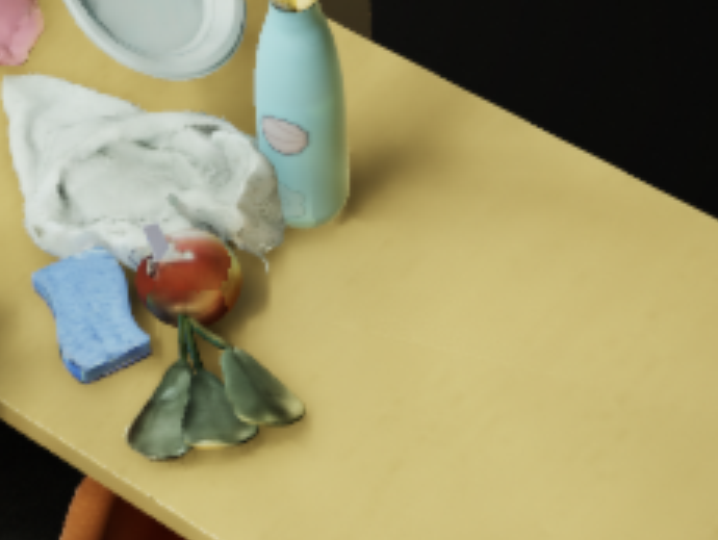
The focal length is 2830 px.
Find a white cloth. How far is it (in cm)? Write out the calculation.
Position in the image: (101, 170)
Endpoints: (126, 265), (151, 112)
Span in pixels = √((151 - 126)² + (265 - 112)²) = 155 px
True span ≈ 12.3 cm
Distance from the camera = focal length × true span / span in pixels = 2830 × 12.3 / 155 = 224.6 cm
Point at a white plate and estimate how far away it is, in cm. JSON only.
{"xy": [157, 20], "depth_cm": 220.8}
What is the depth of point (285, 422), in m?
2.095
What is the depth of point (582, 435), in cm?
207.6
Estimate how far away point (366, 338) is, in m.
2.155
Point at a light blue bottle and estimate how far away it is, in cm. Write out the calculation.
Position in the image: (304, 85)
Endpoints: (256, 117), (346, 112)
Span in pixels = √((346 - 256)² + (117 - 112)²) = 90 px
True span ≈ 6.8 cm
Distance from the camera = focal length × true span / span in pixels = 2830 × 6.8 / 90 = 213.8 cm
